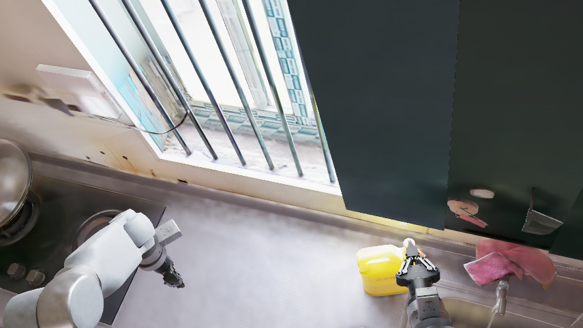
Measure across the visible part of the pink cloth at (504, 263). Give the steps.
Real size ~ 19.4 cm
Endpoints: (471, 261), (554, 266)
Size in the image = sqrt((554 - 471)**2 + (266 - 261)**2) = 83 px
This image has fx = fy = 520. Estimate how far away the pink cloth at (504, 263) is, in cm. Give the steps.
Depth = focal length * real size / size in the image = 520 * 19.4 / 83 = 121.5 cm
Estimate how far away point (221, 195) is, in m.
1.624
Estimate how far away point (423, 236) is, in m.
1.417
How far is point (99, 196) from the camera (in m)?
1.767
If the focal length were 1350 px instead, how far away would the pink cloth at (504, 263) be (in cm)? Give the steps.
Depth = focal length * real size / size in the image = 1350 * 19.4 / 83 = 315.5 cm
